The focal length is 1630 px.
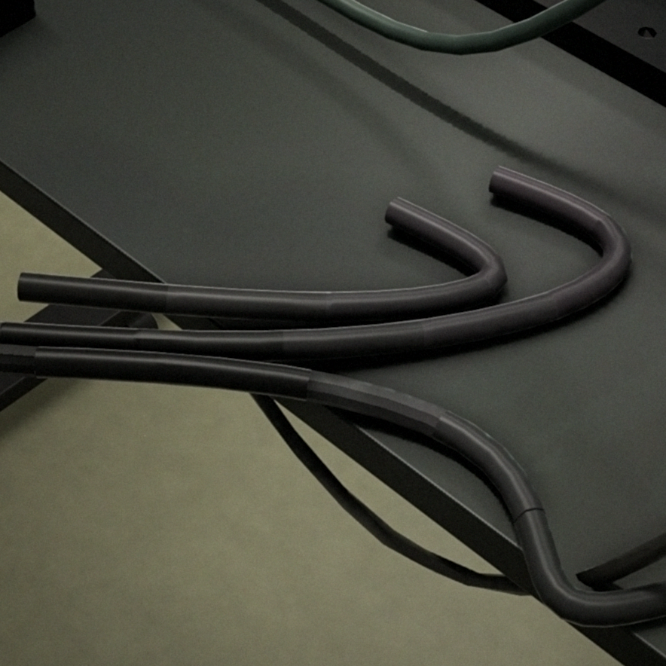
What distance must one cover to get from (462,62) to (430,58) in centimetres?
1.1

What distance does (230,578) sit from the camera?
5.423 feet

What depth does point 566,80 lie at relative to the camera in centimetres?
52.6

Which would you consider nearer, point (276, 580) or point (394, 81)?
point (394, 81)

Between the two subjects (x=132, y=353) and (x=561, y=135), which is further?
(x=561, y=135)

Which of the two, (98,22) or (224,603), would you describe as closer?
(98,22)

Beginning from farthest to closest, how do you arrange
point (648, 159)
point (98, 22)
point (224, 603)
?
1. point (224, 603)
2. point (98, 22)
3. point (648, 159)

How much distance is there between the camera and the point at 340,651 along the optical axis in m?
1.598

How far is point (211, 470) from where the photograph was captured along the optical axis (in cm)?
174.4

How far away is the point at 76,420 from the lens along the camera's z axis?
1788 mm

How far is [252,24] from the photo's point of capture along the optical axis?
545 millimetres

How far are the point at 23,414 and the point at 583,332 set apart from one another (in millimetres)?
1402

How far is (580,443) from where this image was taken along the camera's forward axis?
0.429 metres

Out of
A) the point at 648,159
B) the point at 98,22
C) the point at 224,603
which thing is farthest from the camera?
the point at 224,603

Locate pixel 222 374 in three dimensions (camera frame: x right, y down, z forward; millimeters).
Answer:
(-29, 11, 430)

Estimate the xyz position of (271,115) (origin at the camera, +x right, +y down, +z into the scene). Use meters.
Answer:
(-0.019, -0.069, 0.515)

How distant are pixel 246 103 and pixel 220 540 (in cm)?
120.4

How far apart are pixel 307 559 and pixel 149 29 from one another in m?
1.175

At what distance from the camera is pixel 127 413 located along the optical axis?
1794 millimetres

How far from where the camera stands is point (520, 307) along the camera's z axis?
0.449 meters

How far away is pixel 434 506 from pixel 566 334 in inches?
2.59

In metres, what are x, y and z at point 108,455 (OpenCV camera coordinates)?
(-0.242, 0.132, 1.756)

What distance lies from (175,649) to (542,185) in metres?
1.193
